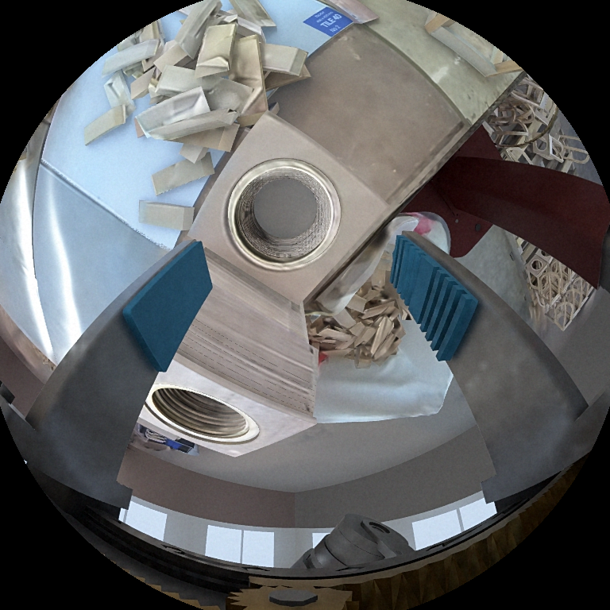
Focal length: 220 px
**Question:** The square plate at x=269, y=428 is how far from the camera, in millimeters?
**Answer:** That's 134 millimeters.

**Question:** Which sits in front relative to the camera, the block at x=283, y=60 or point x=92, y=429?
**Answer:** point x=92, y=429

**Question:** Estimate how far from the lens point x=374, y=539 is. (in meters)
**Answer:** It's 0.085 meters away.

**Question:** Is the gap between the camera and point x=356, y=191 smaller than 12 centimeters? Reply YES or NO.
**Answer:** NO

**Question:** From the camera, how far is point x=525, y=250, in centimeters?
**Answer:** The camera is 84.8 centimeters from point x=525, y=250.

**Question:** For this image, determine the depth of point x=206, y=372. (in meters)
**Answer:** The depth is 0.104 meters.

